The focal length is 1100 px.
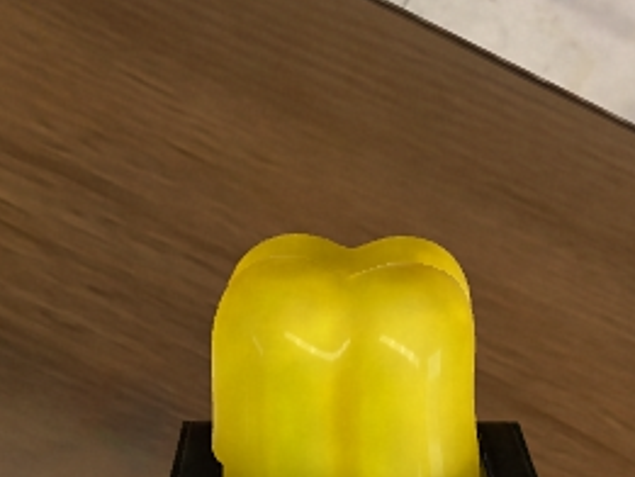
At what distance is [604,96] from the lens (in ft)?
3.12

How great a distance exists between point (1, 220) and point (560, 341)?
13.5cm

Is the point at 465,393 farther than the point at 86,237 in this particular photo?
No

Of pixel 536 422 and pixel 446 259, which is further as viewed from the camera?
pixel 536 422

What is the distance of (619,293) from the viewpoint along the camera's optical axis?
262mm

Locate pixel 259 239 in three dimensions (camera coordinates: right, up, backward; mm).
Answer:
(-14, 0, -256)

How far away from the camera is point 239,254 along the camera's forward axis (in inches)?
10.14

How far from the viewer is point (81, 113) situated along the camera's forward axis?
0.811ft

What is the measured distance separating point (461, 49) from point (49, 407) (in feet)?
0.43

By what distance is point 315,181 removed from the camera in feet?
0.83

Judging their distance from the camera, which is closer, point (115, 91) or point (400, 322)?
point (400, 322)

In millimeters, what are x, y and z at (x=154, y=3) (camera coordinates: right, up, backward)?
(-35, 50, -240)

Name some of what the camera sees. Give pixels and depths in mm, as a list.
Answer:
- yellow bell pepper (373,383): 146 mm

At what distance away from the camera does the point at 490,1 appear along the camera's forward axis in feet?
3.04

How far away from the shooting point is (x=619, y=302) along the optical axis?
262mm

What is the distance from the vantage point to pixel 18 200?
0.25 metres

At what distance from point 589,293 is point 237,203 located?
0.282 ft

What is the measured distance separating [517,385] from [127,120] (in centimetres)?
11.2
